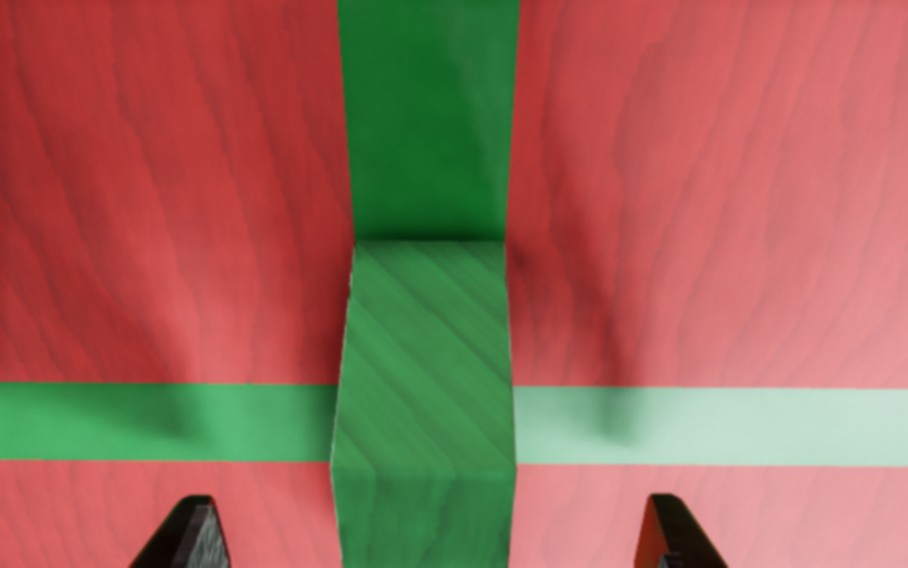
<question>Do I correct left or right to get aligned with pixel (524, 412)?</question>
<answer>right</answer>
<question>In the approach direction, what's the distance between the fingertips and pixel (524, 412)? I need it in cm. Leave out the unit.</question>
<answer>1.0</answer>
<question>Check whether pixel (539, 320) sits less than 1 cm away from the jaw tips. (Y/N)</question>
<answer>N</answer>
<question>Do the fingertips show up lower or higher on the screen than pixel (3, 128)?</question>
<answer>lower</answer>
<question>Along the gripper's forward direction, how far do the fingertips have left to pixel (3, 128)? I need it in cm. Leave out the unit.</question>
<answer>0.9</answer>
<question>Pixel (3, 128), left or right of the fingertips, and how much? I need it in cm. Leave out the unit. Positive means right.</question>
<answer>-3.6</answer>
